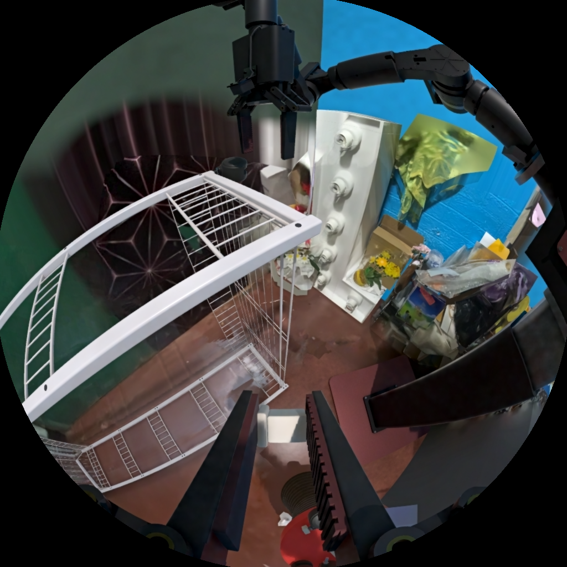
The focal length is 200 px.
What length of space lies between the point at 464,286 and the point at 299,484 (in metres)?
0.961

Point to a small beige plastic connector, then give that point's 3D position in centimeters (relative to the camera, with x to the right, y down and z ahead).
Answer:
[290,423], at (0.3, 6.5, 7.7)

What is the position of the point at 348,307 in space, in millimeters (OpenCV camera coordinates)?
(346, 125, 1013)

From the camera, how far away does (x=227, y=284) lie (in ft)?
0.516

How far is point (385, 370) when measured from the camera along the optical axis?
844 millimetres

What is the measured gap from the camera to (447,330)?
0.608m

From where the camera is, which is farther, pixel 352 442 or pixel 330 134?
pixel 352 442

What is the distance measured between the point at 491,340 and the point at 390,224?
0.723m

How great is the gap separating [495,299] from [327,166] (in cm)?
80.7

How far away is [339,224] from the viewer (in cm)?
77.0

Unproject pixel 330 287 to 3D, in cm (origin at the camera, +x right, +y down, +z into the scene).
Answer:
(26.0, 2.0, 108.3)

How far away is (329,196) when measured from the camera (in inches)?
28.27

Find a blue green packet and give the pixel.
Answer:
(433, 307)

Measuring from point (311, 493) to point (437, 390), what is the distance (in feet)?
1.749

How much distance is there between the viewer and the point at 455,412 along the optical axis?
277mm

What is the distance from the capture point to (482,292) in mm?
464

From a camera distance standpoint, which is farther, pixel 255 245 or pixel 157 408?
pixel 157 408

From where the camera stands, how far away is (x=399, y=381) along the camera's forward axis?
0.800 metres

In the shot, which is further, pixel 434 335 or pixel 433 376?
pixel 434 335

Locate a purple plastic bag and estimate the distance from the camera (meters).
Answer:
(501, 298), 0.397 meters
